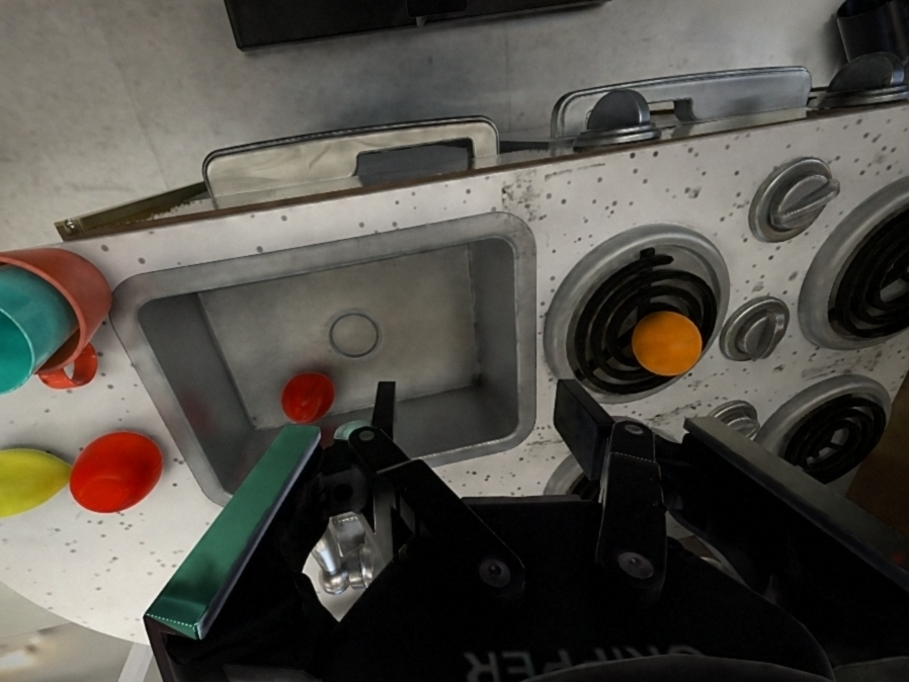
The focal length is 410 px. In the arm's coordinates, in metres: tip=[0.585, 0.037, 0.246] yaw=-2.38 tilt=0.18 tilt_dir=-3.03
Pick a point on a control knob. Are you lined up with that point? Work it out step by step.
Control knob: pixel (626, 114)
Going straight down, the gripper lands at: (412, 273)
Offset right in the picture ≈ 0.140 m
Offset up in the picture ≈ 0.107 m
Picture right, in the arm's axes = (cos(yaw), sin(yaw)) = (cos(-2.38), sin(-2.38)) = (-0.724, -0.690)
Picture up, in the arm's axes = (-sin(yaw), cos(yaw)) = (0.690, -0.724)
Move = offset right * picture right + offset up * picture up = 0.140 * (-0.724, -0.690) + 0.107 * (0.690, -0.724) = (-0.028, -0.174) m
Goal = tip + move = (0.585, 0.037) + (-0.028, -0.174) = (0.557, -0.137) m
Length of the move = sqrt((-0.028)^2 + (-0.174)^2) = 0.176 m
Lined up (within 0.02 m)? 0.176 >= 0.02, so no
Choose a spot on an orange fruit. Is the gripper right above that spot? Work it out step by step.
Orange fruit: pixel (670, 339)
Going straight down, the gripper lands at: (412, 273)
Offset right in the picture ≈ 0.139 m
Offset up in the picture ≈ -0.015 m
Picture right, in the arm's axes = (cos(yaw), sin(yaw)) = (cos(-2.38), sin(-2.38)) = (-0.724, -0.690)
Picture up, in the arm's axes = (-sin(yaw), cos(yaw)) = (0.690, -0.724)
Move = offset right * picture right + offset up * picture up = 0.139 * (-0.724, -0.690) + (-0.015) * (0.690, -0.724) = (-0.111, -0.085) m
Goal = tip + move = (0.585, 0.037) + (-0.111, -0.085) = (0.474, -0.048) m
Length of the move = sqrt((-0.111)^2 + (-0.085)^2) = 0.140 m
Lined up (within 0.02 m)? 0.140 >= 0.02, so no
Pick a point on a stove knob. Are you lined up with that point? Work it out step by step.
Stove knob: pixel (793, 210)
Going straight down, the gripper lands at: (412, 273)
Offset right in the picture ≈ 0.229 m
Offset up in the picture ≈ 0.051 m
Picture right, in the arm's axes = (cos(yaw), sin(yaw)) = (cos(-2.38), sin(-2.38)) = (-0.724, -0.690)
Picture up, in the arm's axes = (-sin(yaw), cos(yaw)) = (0.690, -0.724)
Move = offset right * picture right + offset up * picture up = 0.229 * (-0.724, -0.690) + 0.051 * (0.690, -0.724) = (-0.131, -0.195) m
Goal = tip + move = (0.585, 0.037) + (-0.131, -0.195) = (0.454, -0.158) m
Length of the move = sqrt((-0.131)^2 + (-0.195)^2) = 0.235 m
Lined up (within 0.02 m)? 0.235 >= 0.02, so no
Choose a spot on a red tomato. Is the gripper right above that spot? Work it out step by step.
Red tomato: pixel (120, 457)
Going straight down, the gripper lands at: (412, 273)
Offset right in the picture ≈ -0.190 m
Offset up in the picture ≈ -0.073 m
Picture right, in the arm's axes = (cos(yaw), sin(yaw)) = (cos(-2.38), sin(-2.38)) = (-0.724, -0.690)
Picture up, in the arm's axes = (-sin(yaw), cos(yaw)) = (0.690, -0.724)
Move = offset right * picture right + offset up * picture up = -0.190 * (-0.724, -0.690) + (-0.073) * (0.690, -0.724) = (0.087, 0.184) m
Goal = tip + move = (0.585, 0.037) + (0.087, 0.184) = (0.672, 0.221) m
Length of the move = sqrt(0.087^2 + 0.184^2) = 0.204 m
Lined up (within 0.02 m)? 0.204 >= 0.02, so no
